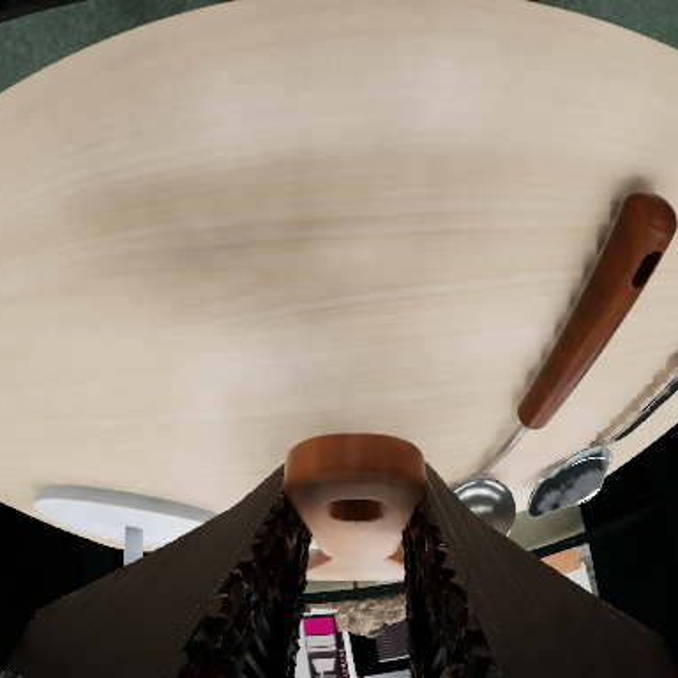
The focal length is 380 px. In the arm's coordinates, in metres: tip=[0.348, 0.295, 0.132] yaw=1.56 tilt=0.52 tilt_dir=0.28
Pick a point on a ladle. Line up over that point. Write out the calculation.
Ladle: pixel (569, 359)
Where the gripper would land: (340, 335)
Error right in the image ≈ 0.084 m
Error up in the image ≈ -0.011 m
Image right, in the arm's axes = (cos(yaw), sin(yaw)) = (cos(1.56), sin(1.56)) = (0.011, 1.000)
Image up, in the arm's axes = (-sin(yaw), cos(yaw)) = (-1.000, 0.011)
Move = error right × image right + error up × image up = 0.084 × (0.011, 1.000) + (-0.011) × (-1.000, 0.011) = (0.012, 0.084) m
New position = tip + move = (0.348, 0.295) + (0.012, 0.084) = (0.360, 0.379) m
Length of the move = √(0.012² + 0.084²) = 0.085 m
Already lined up (within 0.02 m)? 0.085 ≥ 0.02, so no
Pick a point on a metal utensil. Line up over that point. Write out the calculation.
Metal utensil: pixel (572, 488)
Where the gripper would land: (340, 335)
Error right in the image ≈ 0.227 m
Error up in the image ≈ -0.272 m
Image right, in the arm's axes = (cos(yaw), sin(yaw)) = (cos(1.56), sin(1.56)) = (0.011, 1.000)
Image up, in the arm's axes = (-sin(yaw), cos(yaw)) = (-1.000, 0.011)
Move = error right × image right + error up × image up = 0.227 × (0.011, 1.000) + (-0.272) × (-1.000, 0.011) = (0.274, 0.224) m
New position = tip + move = (0.348, 0.295) + (0.274, 0.224) = (0.622, 0.519) m
Length of the move = √(0.274² + 0.224²) = 0.354 m
Already lined up (within 0.02 m)? 0.354 ≥ 0.02, so no
